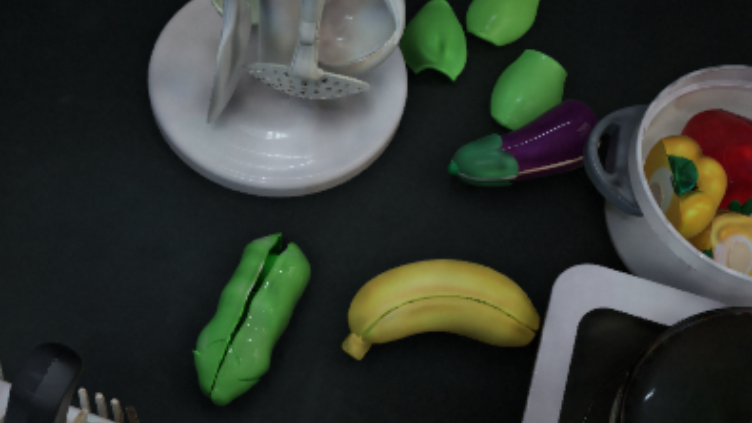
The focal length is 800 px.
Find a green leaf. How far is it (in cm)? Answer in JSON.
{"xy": [507, 16], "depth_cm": 44.7}
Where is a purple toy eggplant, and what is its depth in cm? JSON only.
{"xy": [573, 122], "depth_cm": 39.6}
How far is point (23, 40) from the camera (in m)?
0.447
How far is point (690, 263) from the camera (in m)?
0.352
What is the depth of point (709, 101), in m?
0.401
